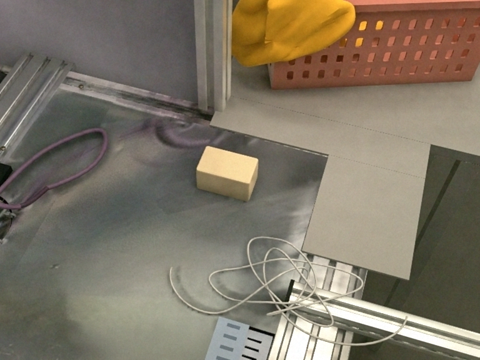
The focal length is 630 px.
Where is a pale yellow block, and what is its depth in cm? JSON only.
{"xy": [224, 169], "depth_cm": 82.5}
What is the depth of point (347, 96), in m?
0.970
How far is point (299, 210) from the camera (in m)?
0.843
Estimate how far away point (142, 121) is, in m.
0.929
